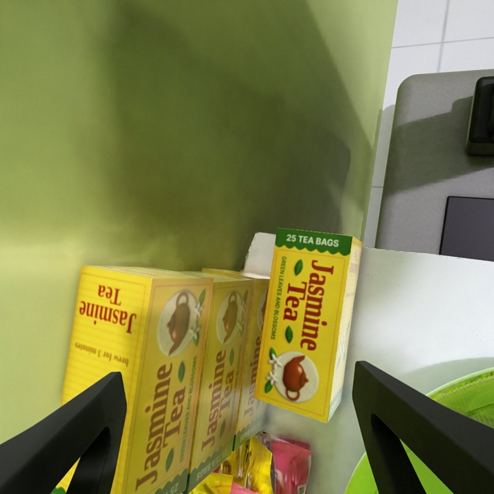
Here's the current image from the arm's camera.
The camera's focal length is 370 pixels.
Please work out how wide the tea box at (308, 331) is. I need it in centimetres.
roughly 7.2 centimeters

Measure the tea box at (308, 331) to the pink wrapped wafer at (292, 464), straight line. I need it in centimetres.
roughly 12.7 centimeters

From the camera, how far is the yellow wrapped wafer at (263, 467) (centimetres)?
roughly 31.5 centimeters

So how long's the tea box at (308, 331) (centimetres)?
roughly 13.8 centimeters

